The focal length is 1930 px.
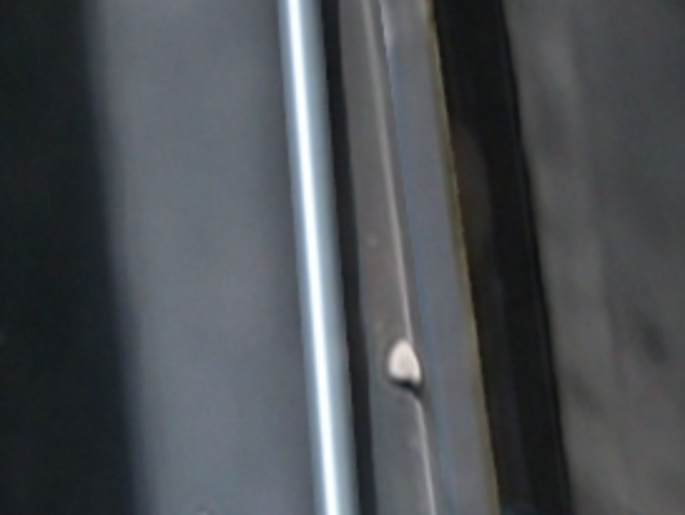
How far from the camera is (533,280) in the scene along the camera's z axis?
1.227 ft

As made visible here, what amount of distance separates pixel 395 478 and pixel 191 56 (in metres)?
0.093

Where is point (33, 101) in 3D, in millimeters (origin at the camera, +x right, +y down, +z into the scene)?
(-61, -31, 378)

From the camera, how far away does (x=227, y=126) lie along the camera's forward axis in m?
0.386

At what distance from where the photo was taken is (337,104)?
0.391 metres

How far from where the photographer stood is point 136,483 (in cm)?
37.0

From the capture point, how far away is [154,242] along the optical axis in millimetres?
379

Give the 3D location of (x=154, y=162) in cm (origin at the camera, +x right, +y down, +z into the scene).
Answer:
(-3.7, -1.9, 38.1)

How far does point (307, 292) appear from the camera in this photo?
0.376 m

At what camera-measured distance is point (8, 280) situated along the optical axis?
1.219 ft

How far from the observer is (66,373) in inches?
14.60

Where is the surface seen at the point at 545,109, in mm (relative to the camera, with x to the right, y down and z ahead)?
(38, -28, 369)

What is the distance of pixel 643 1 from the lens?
13.32 inches

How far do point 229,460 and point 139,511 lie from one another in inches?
0.80
